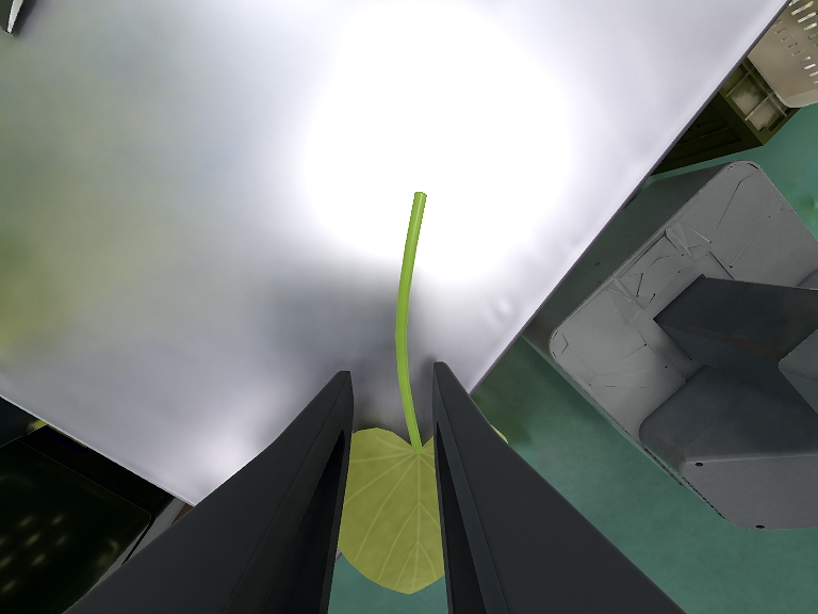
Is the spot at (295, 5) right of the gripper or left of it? Left, I think.
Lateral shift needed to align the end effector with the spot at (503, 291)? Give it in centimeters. Roughly 3.2 cm right for the spot at (503, 291).
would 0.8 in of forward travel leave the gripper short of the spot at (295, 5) yep
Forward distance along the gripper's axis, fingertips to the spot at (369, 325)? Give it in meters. Still 0.013 m.
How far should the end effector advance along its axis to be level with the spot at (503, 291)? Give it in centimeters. Looks like 1.8 cm.
